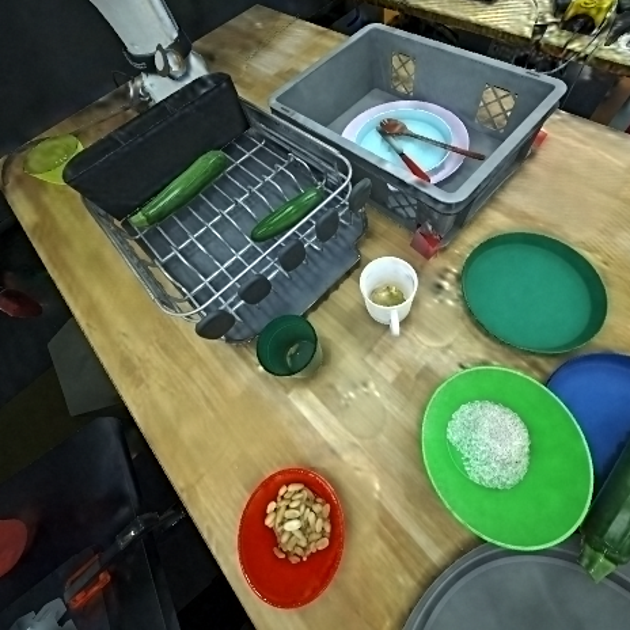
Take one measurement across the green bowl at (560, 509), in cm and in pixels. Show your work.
Actual span ≈ 15.8 cm
Edges: (452, 513), (562, 403)
Span in pixels = √((562 − 452)² + (513 − 403)²) = 156 px
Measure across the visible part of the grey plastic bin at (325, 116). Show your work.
Actual span ≈ 40.6 cm
Edges: (350, 37), (505, 180)
Span in pixels = √((505 − 350)² + (180 − 37)²) = 211 px
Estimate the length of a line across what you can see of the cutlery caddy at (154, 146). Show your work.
Actual span ≈ 29.9 cm
Edges: (85, 196), (236, 89)
Span in pixels = √((236 − 85)² + (196 − 89)²) = 185 px
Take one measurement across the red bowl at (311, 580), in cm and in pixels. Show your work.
Actual span ≈ 10.9 cm
Edges: (237, 539), (343, 539)
Span in pixels = 343 − 237 = 106 px
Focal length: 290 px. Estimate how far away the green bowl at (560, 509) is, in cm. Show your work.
Depth = focal length × actual span ÷ span in pixels = 290 × 15.8 ÷ 156 = 29.4 cm
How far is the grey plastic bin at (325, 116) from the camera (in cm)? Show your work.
Depth = focal length × actual span ÷ span in pixels = 290 × 40.6 ÷ 211 = 55.8 cm
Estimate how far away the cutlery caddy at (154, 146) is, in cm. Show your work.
Depth = focal length × actual span ÷ span in pixels = 290 × 29.9 ÷ 185 = 46.9 cm
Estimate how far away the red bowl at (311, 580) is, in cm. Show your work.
Depth = focal length × actual span ÷ span in pixels = 290 × 10.9 ÷ 106 = 29.8 cm
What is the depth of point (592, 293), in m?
0.41
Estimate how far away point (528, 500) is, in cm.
30.3
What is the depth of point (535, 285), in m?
0.42
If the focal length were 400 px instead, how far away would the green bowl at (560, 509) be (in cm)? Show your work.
Depth = focal length × actual span ÷ span in pixels = 400 × 15.8 ÷ 156 = 40.5 cm
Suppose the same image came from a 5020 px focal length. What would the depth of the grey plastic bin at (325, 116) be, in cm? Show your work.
Depth = focal length × actual span ÷ span in pixels = 5020 × 40.6 ÷ 211 = 965.9 cm
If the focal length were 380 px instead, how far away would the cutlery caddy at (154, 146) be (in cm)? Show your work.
Depth = focal length × actual span ÷ span in pixels = 380 × 29.9 ÷ 185 = 61.4 cm
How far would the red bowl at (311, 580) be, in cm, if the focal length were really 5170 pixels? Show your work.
Depth = focal length × actual span ÷ span in pixels = 5170 × 10.9 ÷ 106 = 531.6 cm
